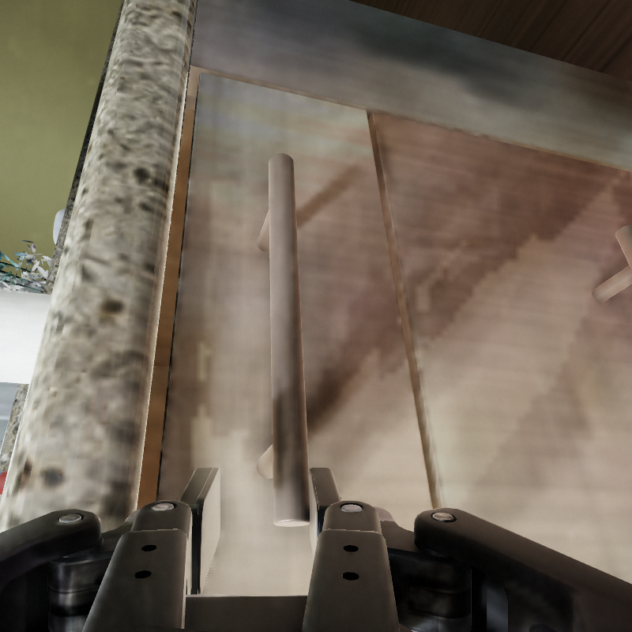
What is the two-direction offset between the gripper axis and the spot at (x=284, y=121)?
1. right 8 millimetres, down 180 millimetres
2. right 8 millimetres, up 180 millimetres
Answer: 2.
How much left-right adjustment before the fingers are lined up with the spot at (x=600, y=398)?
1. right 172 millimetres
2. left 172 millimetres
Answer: 1.
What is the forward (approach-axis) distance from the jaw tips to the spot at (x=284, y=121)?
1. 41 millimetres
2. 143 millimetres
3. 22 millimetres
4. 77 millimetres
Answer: 2.
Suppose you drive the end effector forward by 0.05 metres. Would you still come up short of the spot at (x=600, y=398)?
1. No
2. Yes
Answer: 2.
